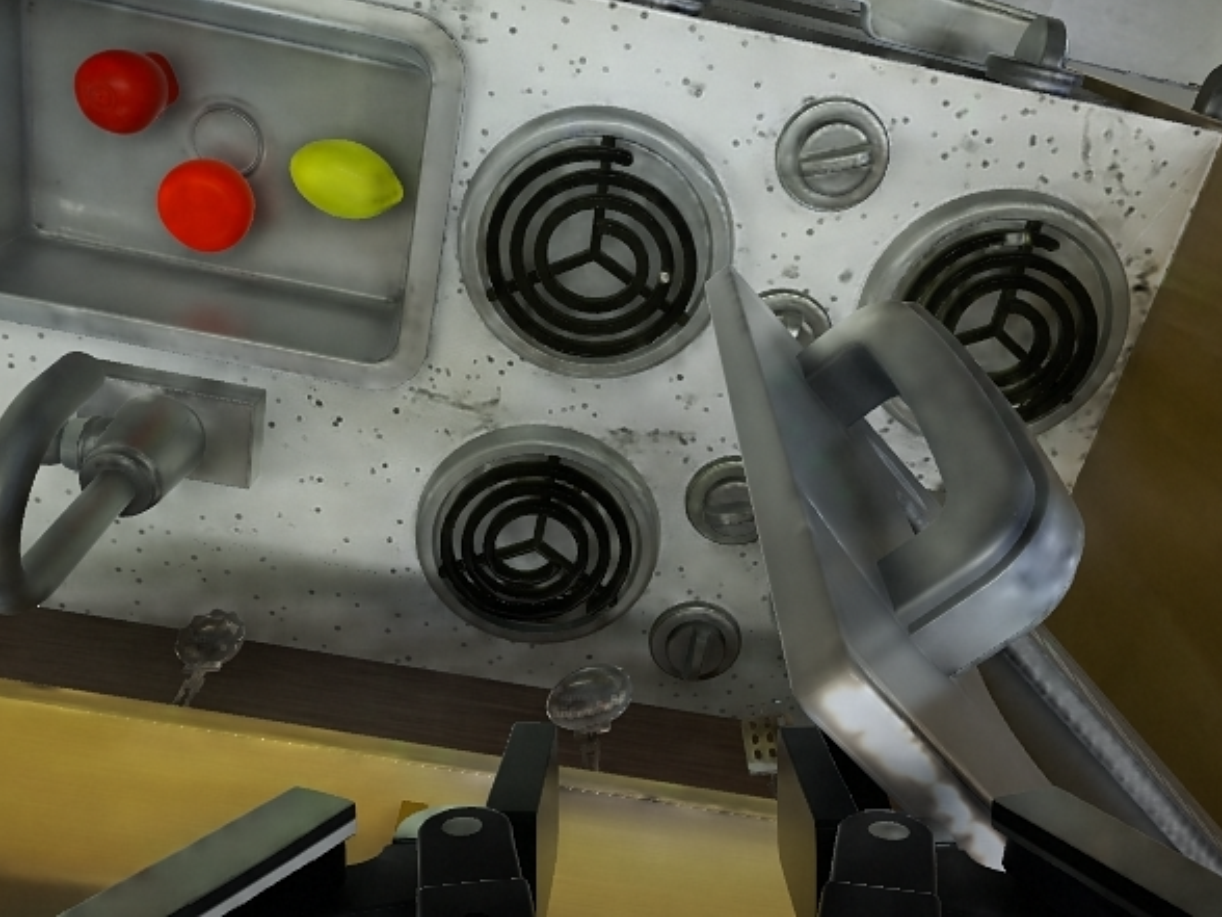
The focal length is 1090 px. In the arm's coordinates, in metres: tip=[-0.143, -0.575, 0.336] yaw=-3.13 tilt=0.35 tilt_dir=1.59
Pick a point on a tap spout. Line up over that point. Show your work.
Tap spout: at (9, 462)
Where the gripper would land: (638, 210)
Gap right in the picture: about -0.223 m
Gap up in the picture: about -0.047 m
Picture right, in the arm's axes = (cos(yaw), sin(yaw)) = (cos(-3.13), sin(-3.13)) = (-1.000, -0.012)
Picture up, in the arm's axes = (-sin(yaw), cos(yaw)) = (0.012, -1.000)
Move = gap right * picture right + gap up * picture up = -0.223 * (-1.000, -0.012) + (-0.047) * (0.012, -1.000) = (0.222, 0.050) m
Target = tip + move = (-0.143, -0.575) + (0.222, 0.050) = (0.079, -0.525) m
Distance to move = sqrt(0.222^2 + 0.050^2) = 0.228 m
Lined up before moving (within 0.02 m)? 0.228 >= 0.02, so no
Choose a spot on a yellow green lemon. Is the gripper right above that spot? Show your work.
Yellow green lemon: at (348, 175)
Where the gripper would land: (638, 210)
Gap right in the picture: about -0.146 m
Gap up in the picture: about 0.007 m
Picture right, in the arm's axes = (cos(yaw), sin(yaw)) = (cos(-3.13), sin(-3.13)) = (-1.000, -0.012)
Picture up, in the arm's axes = (-sin(yaw), cos(yaw)) = (0.012, -1.000)
Move = gap right * picture right + gap up * picture up = -0.146 * (-1.000, -0.012) + 0.007 * (0.012, -1.000) = (0.146, -0.005) m
Target = tip + move = (-0.143, -0.575) + (0.146, -0.005) = (0.003, -0.580) m
Distance to move = sqrt(0.146^2 + (-0.005)^2) = 0.146 m
Lined up (within 0.02 m)? 0.146 >= 0.02, so no
